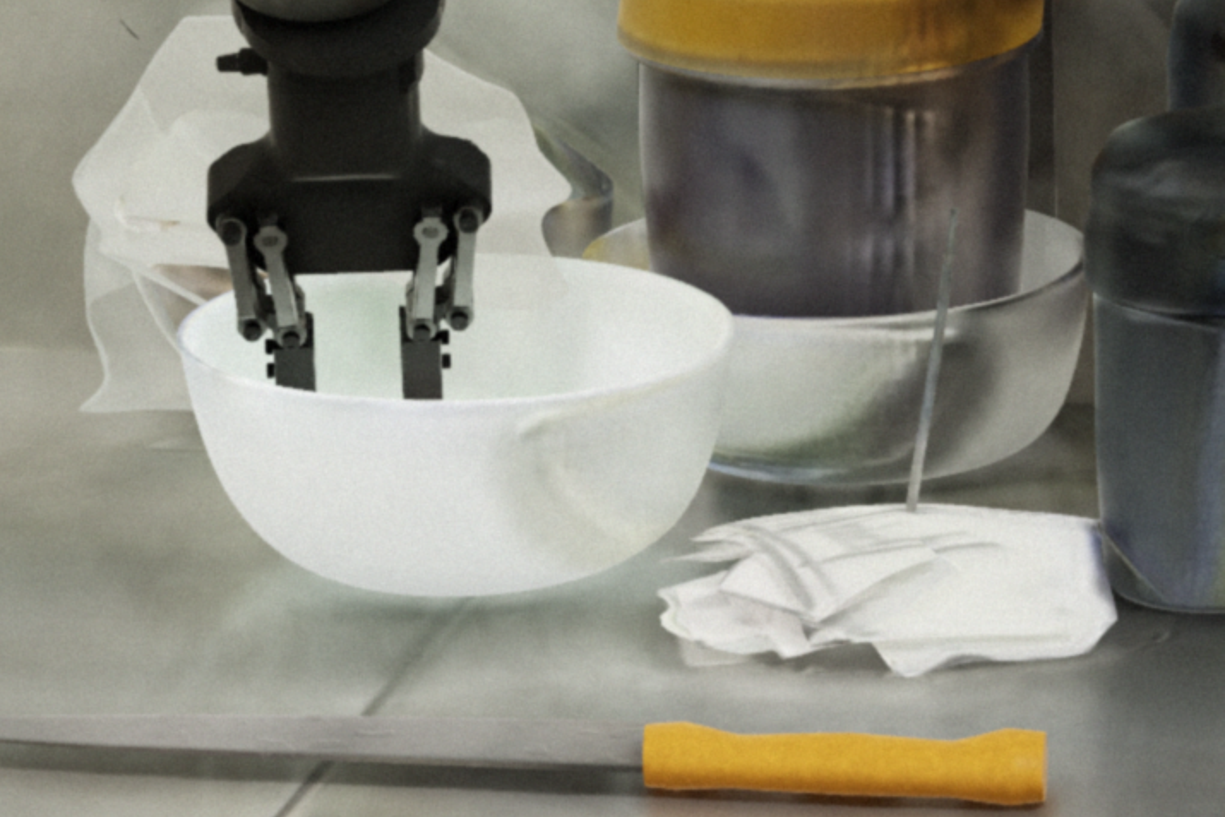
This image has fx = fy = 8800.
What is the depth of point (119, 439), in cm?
312.7
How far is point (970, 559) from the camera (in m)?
2.847
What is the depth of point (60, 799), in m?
2.738
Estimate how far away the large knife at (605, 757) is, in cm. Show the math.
Actual size ~ 32.4 cm
Endpoints: (24, 744), (1046, 767)
Size in pixels = sqrt((1046 - 24)**2 + (767 - 744)**2) = 1022 px
Depth = focal length * actual size / size in pixels = 8800 * 32.4 / 1022 = 279.0 cm
